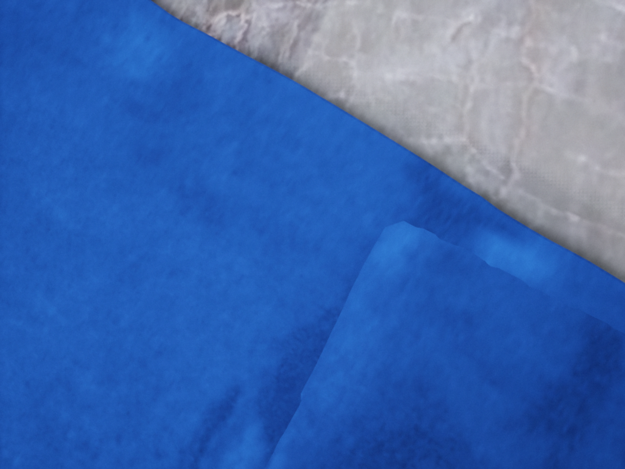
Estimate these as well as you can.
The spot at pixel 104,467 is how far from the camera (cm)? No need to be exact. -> The spot at pixel 104,467 is at a depth of 15cm.
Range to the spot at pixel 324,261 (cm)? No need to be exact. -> From the viewpoint of this photo, the spot at pixel 324,261 is 14cm away.
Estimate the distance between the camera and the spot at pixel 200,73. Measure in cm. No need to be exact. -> In this image, the depth of the spot at pixel 200,73 is roughly 15cm.
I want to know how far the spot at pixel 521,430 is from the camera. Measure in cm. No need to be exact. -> From the lens, the spot at pixel 521,430 is about 12cm away.
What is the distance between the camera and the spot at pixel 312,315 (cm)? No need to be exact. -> The spot at pixel 312,315 appears at a camera distance of 14cm.
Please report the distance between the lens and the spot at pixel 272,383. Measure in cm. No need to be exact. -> Relative to the camera, the spot at pixel 272,383 sits at a depth of 14cm.
